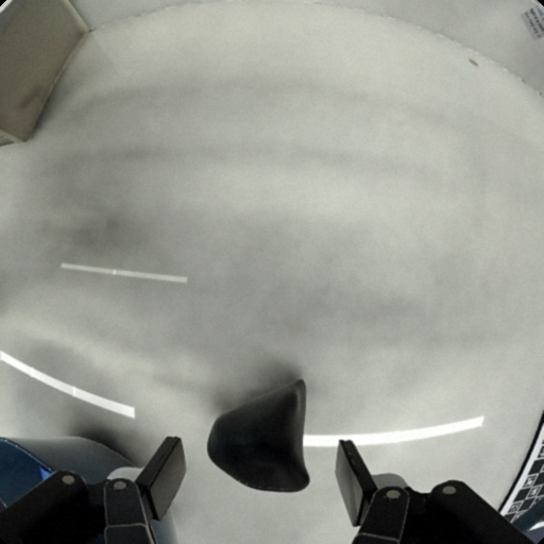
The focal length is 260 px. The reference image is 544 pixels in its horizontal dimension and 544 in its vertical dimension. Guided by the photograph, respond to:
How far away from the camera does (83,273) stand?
0.14 meters

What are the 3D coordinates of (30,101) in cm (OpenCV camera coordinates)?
(-22.8, -16.1, 13.2)

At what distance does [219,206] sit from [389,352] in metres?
0.13

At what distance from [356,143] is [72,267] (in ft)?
0.66

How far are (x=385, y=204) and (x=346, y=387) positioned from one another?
0.11 metres

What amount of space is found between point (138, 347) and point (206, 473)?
94 millimetres

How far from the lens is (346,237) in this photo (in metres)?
0.14

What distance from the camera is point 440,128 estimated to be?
0.14m

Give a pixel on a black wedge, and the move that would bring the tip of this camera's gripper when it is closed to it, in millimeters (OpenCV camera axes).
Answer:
[262, 441], offset (3, -27, -26)

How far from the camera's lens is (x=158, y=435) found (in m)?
0.14

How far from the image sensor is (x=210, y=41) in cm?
15.1

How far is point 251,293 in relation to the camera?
0.456ft

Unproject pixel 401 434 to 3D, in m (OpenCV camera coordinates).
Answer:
(0.083, 0.105, 0.133)

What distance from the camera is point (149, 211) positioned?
0.467ft

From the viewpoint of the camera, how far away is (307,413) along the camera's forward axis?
0.14 m
